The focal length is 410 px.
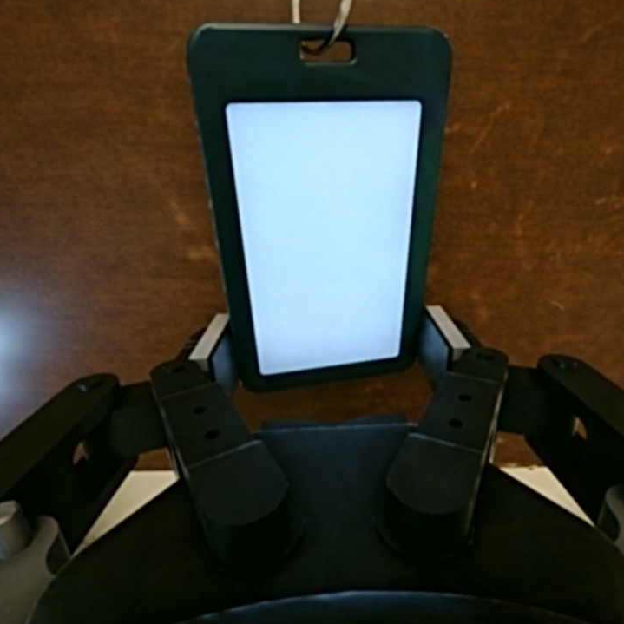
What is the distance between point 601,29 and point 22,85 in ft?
0.70

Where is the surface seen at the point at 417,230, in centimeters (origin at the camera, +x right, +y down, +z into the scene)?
(3.5, -2.6, 12.9)

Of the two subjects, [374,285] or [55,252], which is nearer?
[374,285]

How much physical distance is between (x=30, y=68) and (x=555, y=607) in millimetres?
209

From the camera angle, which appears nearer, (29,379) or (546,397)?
(546,397)

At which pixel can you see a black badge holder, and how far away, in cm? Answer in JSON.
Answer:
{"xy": [324, 235], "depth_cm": 12.6}

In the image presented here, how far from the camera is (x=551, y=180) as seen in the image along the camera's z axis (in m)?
0.17

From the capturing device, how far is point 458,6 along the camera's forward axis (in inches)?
5.70

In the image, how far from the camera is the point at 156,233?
17.8 centimetres

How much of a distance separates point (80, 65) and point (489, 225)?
0.553 feet

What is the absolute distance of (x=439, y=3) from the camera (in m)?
0.14

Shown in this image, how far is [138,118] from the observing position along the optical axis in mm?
162

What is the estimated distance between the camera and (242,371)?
0.476 feet

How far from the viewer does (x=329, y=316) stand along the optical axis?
141mm

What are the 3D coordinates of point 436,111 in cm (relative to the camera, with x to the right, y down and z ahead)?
(3.5, -5.5, 11.2)

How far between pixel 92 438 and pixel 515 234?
17.3 cm

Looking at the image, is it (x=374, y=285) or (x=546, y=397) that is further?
(x=374, y=285)

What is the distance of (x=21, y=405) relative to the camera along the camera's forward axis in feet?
0.70
